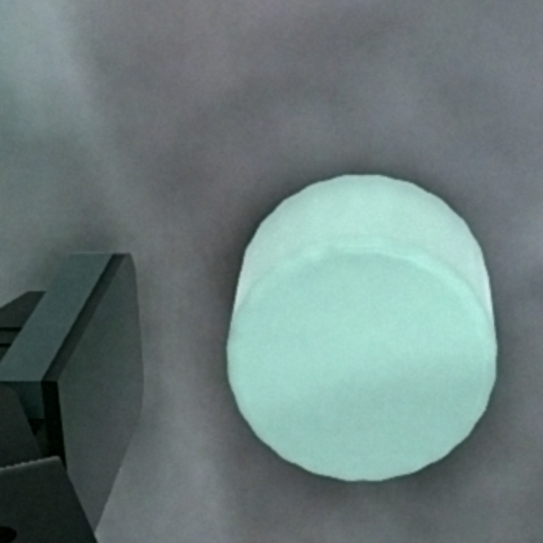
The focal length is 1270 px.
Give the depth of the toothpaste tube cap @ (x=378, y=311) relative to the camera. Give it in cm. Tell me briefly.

Around 14.3 cm.

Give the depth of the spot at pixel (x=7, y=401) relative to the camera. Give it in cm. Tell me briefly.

Around 11.5 cm.

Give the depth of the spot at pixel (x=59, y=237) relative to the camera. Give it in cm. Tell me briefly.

Around 16.7 cm.

